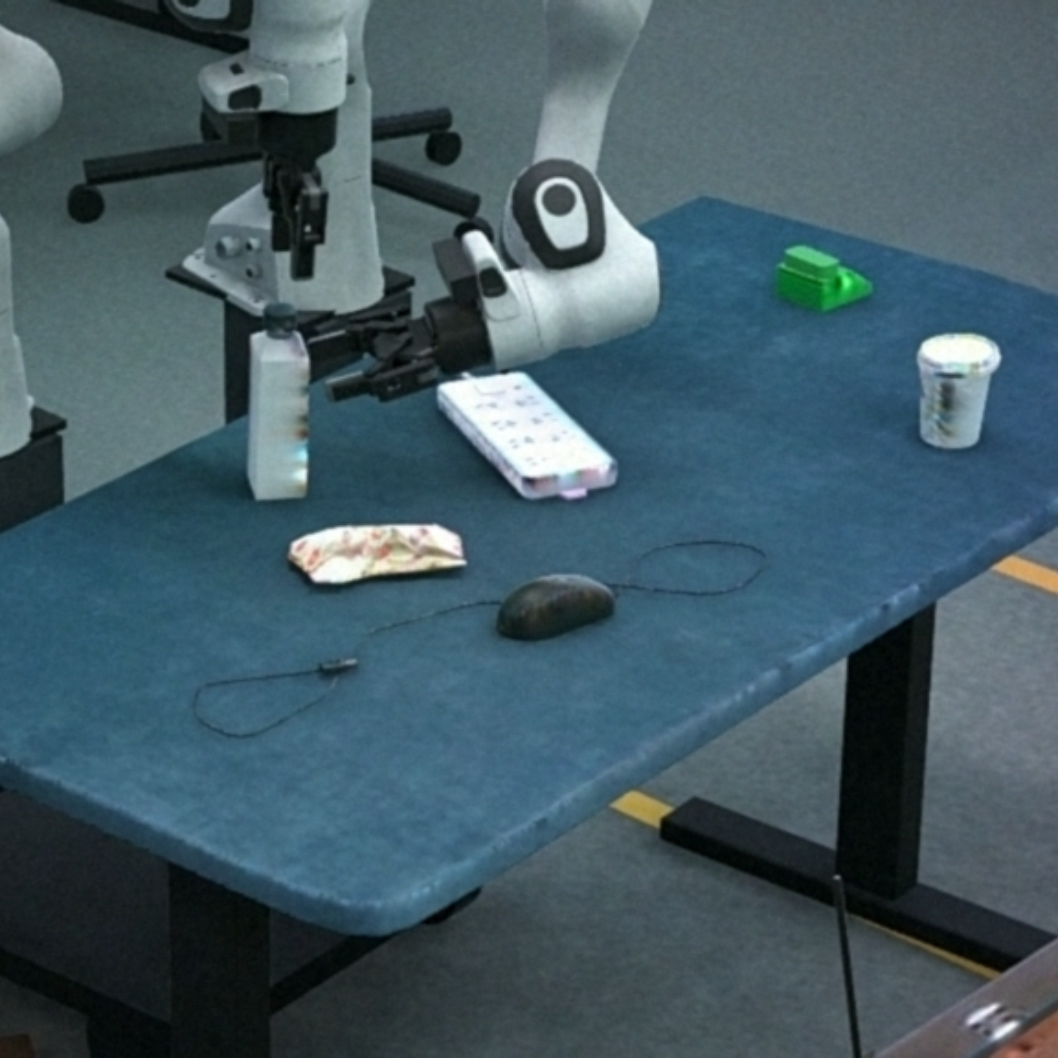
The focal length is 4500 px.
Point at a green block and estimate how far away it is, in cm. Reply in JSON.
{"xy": [796, 283], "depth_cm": 471.4}
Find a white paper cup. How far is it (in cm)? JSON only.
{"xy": [956, 403], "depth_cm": 437.2}
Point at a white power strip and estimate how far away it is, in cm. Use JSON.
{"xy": [548, 461], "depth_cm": 430.2}
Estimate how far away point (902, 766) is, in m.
4.855
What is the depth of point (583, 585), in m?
4.047
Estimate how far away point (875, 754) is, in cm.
487.1
